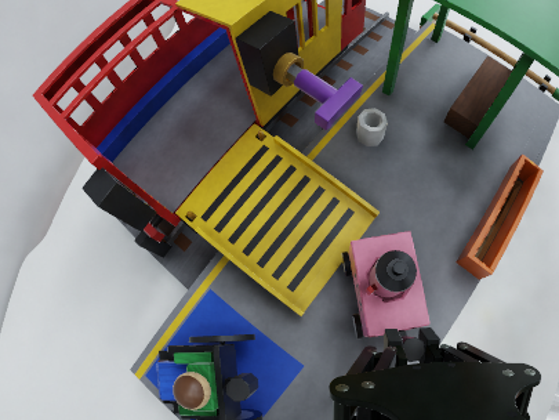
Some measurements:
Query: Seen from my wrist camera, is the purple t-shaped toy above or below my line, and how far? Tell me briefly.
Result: Just 5.8 in up.
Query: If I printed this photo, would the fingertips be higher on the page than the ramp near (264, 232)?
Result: No.
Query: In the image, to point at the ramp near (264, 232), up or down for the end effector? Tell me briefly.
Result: Should be up.
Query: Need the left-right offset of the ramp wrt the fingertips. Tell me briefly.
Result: I'd say 3.7 in to the left.
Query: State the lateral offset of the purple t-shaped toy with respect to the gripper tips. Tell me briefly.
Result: Estimate: 2.1 in to the left.
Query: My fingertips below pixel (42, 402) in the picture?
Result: No.
